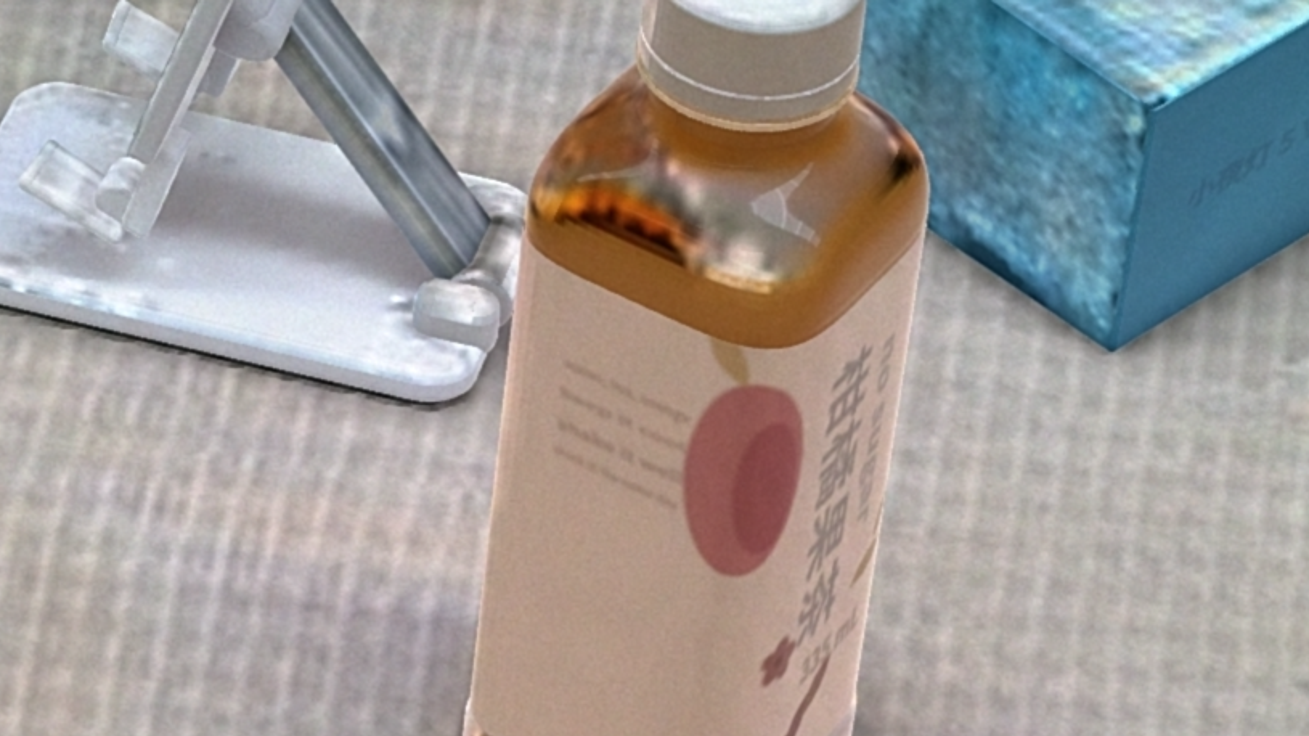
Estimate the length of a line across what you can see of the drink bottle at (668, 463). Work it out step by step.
Actual size ≈ 7.1 cm
Edges: (499, 439), (884, 494)
Size in the image = √((884 - 499)² + (494 - 439)²) = 389 px
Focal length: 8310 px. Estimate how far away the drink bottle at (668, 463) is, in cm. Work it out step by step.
Distance = focal length · actual size / size in the image = 8310 · 7.1 / 389 = 151.7 cm
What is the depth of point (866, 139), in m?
1.439
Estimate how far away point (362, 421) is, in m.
1.609
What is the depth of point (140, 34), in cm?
164.9
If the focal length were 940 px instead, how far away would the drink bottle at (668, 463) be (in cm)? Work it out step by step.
Distance = focal length · actual size / size in the image = 940 · 7.1 / 389 = 17.2 cm
